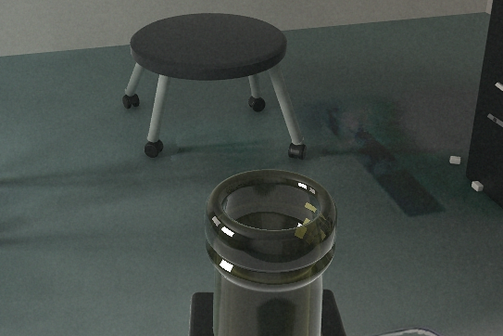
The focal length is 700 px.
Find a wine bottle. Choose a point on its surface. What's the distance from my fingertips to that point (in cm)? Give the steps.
Where the fingertips would meet: pixel (260, 320), depth ≈ 19.7 cm
Wine bottle: pixel (267, 327), depth ≈ 15.7 cm
Ahead = object depth - fingertip depth = 15.7 - 19.7 = -4.0 cm
Right of the fingertips ≈ -0.1 cm
Down from the fingertips ≈ -0.8 cm
Total distance = sqrt(ahead^2 + right^2 + down^2) = sqrt((-4.0)^2 + (-0.1)^2 + (-0.8)^2) = 4.1 cm
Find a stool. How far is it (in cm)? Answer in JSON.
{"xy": [220, 33], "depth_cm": 212.0}
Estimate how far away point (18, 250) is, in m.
1.967
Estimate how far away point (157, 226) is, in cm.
206.4
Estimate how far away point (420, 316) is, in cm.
172.0
